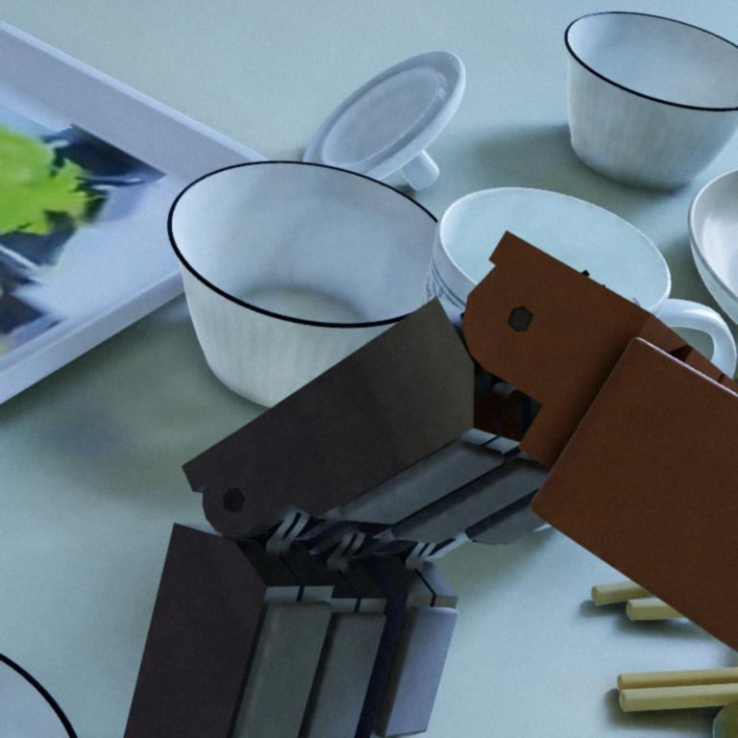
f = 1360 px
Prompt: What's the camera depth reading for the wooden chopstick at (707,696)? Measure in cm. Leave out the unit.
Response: 43.9

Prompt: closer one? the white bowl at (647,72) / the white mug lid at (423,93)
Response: white mug lid

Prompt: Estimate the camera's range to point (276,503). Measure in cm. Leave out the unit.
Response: 26.5

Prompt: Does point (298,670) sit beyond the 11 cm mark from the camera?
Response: Yes.

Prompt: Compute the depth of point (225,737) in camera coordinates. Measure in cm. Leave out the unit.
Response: 26.2

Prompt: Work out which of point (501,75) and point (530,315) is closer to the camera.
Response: point (530,315)

